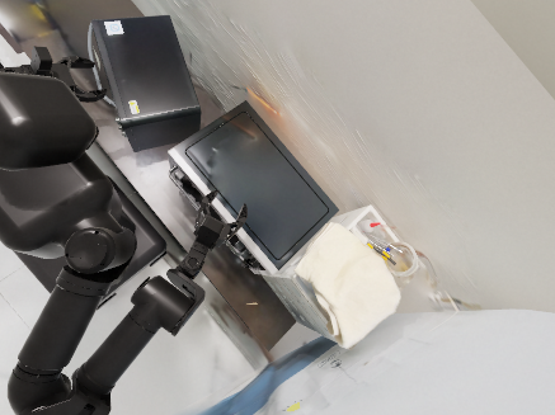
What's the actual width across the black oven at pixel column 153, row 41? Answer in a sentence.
The width of the black oven at pixel column 153, row 41 is about 10.6 inches.
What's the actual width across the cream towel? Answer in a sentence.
Edge to edge, the cream towel spans about 11.5 inches.
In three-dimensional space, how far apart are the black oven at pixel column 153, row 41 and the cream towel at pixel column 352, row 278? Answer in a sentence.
Measured in 3D, the distance from the black oven at pixel column 153, row 41 to the cream towel at pixel column 352, row 278 is 42.1 inches.
